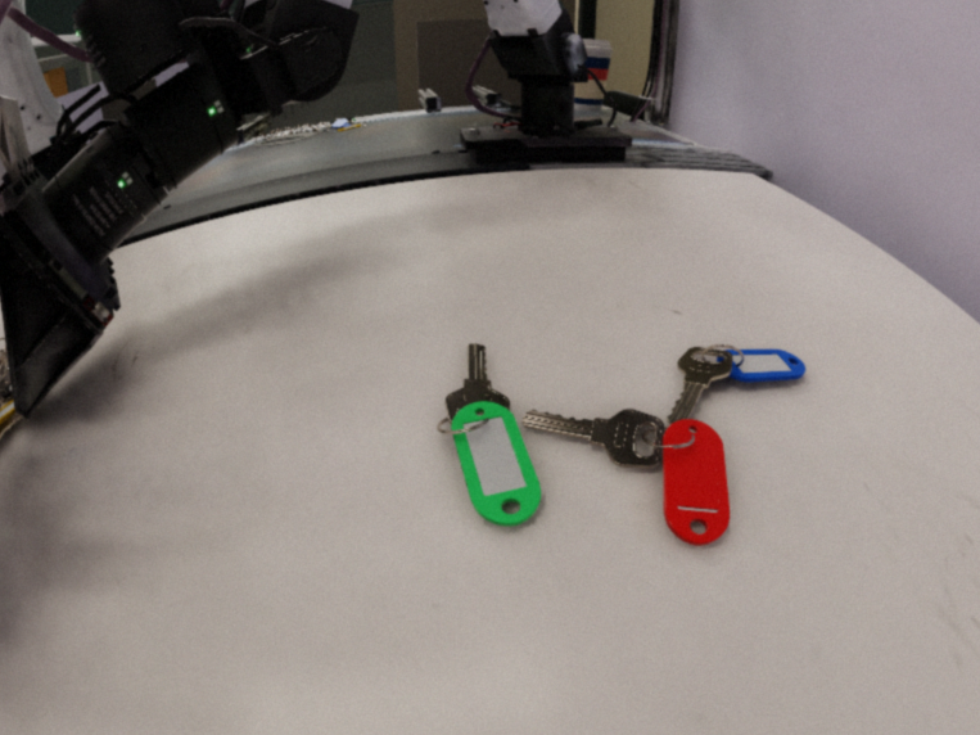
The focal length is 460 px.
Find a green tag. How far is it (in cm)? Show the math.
Pixel: (490, 446)
Opposite edges: (463, 472), (527, 454)
Size in the image = sqrt((527 - 463)^2 + (472 - 454)^2) = 66 px
Real size ≈ 2.2 cm
Depth = focal length * real size / size in the image = 460 * 2.2 / 66 = 15.3 cm
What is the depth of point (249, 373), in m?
0.19
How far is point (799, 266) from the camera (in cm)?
28.6
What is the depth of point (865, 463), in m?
0.15
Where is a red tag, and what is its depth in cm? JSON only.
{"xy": [704, 497], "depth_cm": 13.7}
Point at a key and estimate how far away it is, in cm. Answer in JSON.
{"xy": [623, 424], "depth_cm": 16.2}
